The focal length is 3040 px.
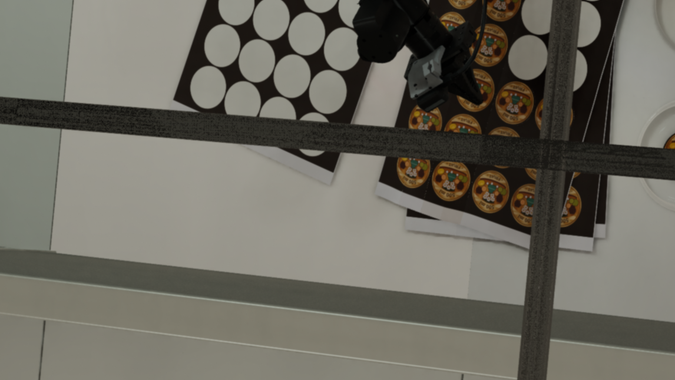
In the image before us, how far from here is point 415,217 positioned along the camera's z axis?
432.3cm

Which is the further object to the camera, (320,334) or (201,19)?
(201,19)

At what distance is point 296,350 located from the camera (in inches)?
128.52

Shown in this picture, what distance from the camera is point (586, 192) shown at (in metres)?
4.175

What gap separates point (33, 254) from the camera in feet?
14.756

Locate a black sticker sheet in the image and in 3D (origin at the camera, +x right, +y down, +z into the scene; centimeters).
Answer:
[599,220], at (36.0, 4.2, 416.4)

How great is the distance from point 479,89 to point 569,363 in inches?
44.16

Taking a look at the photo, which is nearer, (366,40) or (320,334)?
(320,334)

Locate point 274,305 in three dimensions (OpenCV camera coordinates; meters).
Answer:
(-0.068, 0.125, 3.286)

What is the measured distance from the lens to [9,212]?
15.527 ft

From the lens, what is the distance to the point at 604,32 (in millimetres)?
4171

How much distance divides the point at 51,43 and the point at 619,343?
1711 millimetres

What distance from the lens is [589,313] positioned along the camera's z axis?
4.158 m

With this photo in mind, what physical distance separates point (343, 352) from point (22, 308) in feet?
1.444

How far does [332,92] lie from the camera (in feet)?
14.478

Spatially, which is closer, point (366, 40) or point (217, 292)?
point (217, 292)

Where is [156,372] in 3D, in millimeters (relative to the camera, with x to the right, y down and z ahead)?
(-272, 273, 4563)

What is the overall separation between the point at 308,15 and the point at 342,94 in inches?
5.26
